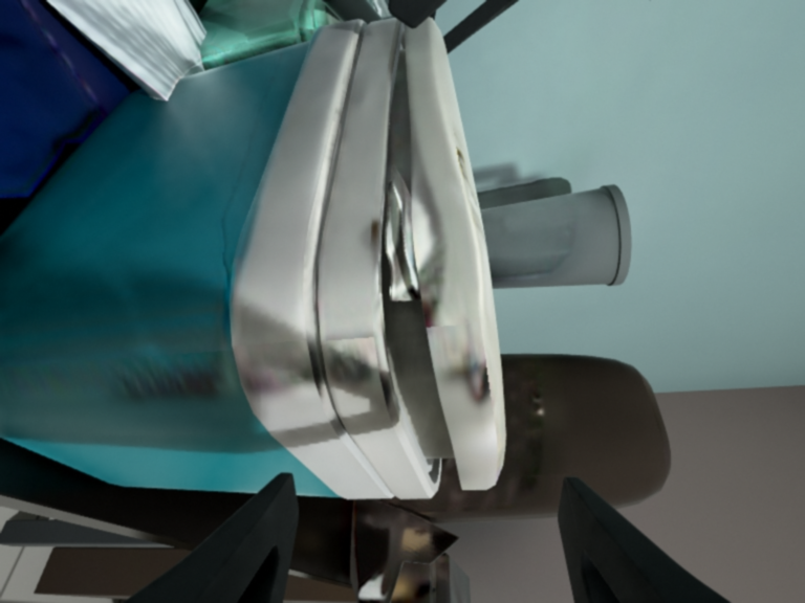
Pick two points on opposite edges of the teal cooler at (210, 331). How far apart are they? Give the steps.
True size ≈ 22.2 cm
Endpoints: (189, 75), (224, 490)
Size in pixels = √((224 - 189)² + (490 - 75)²) = 416 px
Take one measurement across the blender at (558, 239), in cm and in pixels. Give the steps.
True size ≈ 13.1 cm
Endpoints: (552, 197), (565, 285)
Size in pixels = √((565 - 552)² + (285 - 197)²) = 89 px
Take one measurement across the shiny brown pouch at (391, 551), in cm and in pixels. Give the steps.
True size ≈ 13.0 cm
Endpoints: (351, 550), (442, 554)
Size in pixels = √((442 - 351)² + (554 - 550)²) = 91 px
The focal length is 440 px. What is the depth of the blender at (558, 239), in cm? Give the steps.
Distance from the camera = focal length · true size / size in pixels = 440 · 13.1 / 89 = 64.8 cm
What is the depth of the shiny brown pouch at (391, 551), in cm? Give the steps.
Distance from the camera = focal length · true size / size in pixels = 440 · 13.0 / 91 = 62.9 cm
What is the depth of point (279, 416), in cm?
14.0
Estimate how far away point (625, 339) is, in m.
1.127
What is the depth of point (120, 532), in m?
0.270
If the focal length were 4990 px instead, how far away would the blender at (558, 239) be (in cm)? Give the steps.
Distance from the camera = focal length · true size / size in pixels = 4990 · 13.1 / 89 = 734.5 cm
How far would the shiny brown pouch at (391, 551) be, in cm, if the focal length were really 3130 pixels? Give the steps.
Distance from the camera = focal length · true size / size in pixels = 3130 · 13.0 / 91 = 447.1 cm
